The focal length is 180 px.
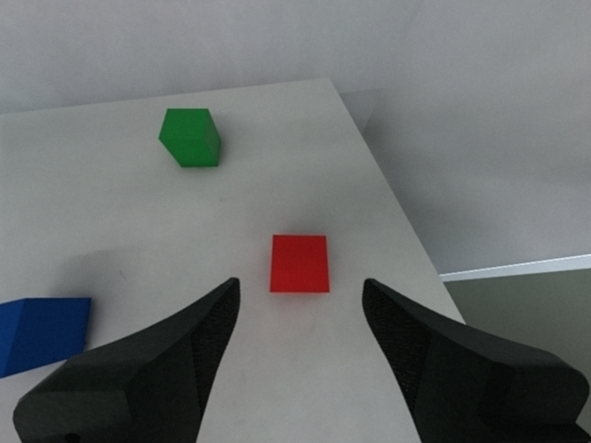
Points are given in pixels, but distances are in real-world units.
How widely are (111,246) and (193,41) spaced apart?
0.948 ft

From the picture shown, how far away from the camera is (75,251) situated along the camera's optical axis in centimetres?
19.5

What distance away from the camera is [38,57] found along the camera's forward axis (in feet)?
0.742

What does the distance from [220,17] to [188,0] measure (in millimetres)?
36

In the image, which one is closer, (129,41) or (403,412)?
(403,412)

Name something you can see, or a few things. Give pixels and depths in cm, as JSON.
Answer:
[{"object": "red cube", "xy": [292, 276], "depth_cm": 14.9}, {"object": "green cube", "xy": [195, 126], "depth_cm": 20.8}]

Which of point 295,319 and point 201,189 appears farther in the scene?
point 201,189

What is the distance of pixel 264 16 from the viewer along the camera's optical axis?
9.65 inches

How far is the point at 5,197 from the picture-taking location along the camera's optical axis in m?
0.215

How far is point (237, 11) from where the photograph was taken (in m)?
0.234

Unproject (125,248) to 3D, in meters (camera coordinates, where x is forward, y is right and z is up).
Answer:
(0.199, -0.189, -0.029)

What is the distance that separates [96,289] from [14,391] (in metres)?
0.086

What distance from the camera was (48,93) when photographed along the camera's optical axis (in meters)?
0.259

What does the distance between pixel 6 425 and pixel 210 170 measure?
0.908 feet

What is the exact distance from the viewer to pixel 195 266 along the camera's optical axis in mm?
195

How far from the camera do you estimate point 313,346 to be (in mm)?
172

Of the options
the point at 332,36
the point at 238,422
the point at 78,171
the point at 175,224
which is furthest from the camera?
the point at 332,36

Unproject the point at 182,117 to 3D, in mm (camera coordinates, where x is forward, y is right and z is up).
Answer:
(213, -134, 124)
